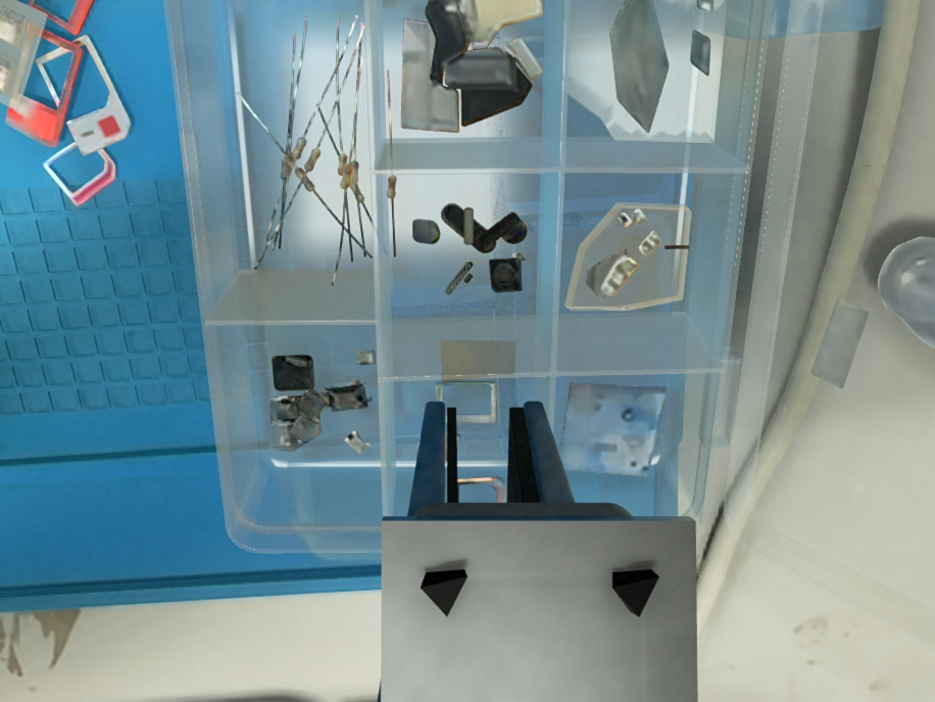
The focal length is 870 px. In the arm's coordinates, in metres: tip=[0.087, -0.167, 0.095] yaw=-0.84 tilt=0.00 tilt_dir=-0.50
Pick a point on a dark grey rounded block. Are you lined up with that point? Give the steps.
Dark grey rounded block: pixel (503, 86)
Where the gripper would land: (477, 385)
Gap right in the image ≈ 0.005 m
Gap up in the image ≈ 0.077 m
Image right, in the arm's axes = (cos(yaw), sin(yaw)) = (cos(-0.84), sin(-0.84)) = (0.667, -0.745)
Image up, in the arm's axes = (-sin(yaw), cos(yaw)) = (0.745, 0.667)
Move = gap right × image right + gap up × image up = 0.005 × (0.667, -0.745) + 0.077 × (0.745, 0.667) = (0.061, 0.048) m
Target = tip + move = (0.087, -0.167) + (0.061, 0.048) = (0.148, -0.119) m
Length of the move = √(0.061² + 0.048²) = 0.078 m
Lined up (within 0.02 m)? 0.078 ≥ 0.02, so no
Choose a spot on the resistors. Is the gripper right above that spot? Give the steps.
Resistors: pixel (352, 167)
Where the gripper would land: (477, 385)
Gap right in the image ≈ -0.028 m
Gap up in the image ≈ 0.061 m
Image right, in the arm's axes = (cos(yaw), sin(yaw)) = (cos(-0.84), sin(-0.84)) = (0.667, -0.745)
Image up, in the arm's axes = (-sin(yaw), cos(yaw)) = (0.745, 0.667)
Move = gap right × image right + gap up × image up = -0.028 × (0.667, -0.745) + 0.061 × (0.745, 0.667) = (0.027, 0.062) m
Target = tip + move = (0.087, -0.167) + (0.027, 0.062) = (0.114, -0.105) m
Length of the move = √(0.027² + 0.062²) = 0.068 m
Lined up (within 0.02 m)? 0.068 ≥ 0.02, so no
